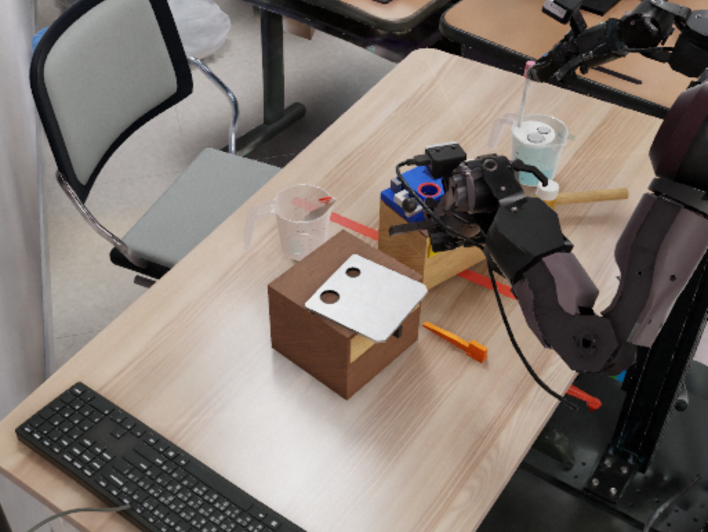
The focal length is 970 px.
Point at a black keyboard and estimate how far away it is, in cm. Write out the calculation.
Location: (130, 469)
Edge pixels: (138, 529), (191, 454)
Apparent size = √((191 − 138)² + (529 − 454)²) = 92 px
True size ≈ 12.1 cm
Distance from the camera = focal length × true size / apparent size = 970 × 12.1 / 92 = 127.6 cm
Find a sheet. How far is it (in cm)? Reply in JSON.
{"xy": [371, 301], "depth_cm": 126.4}
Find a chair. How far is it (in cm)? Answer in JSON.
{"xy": [91, 75], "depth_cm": 190.1}
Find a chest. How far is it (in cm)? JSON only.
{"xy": [327, 357], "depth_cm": 129.1}
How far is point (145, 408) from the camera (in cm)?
132.5
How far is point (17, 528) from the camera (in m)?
1.609
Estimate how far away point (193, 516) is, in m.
1.180
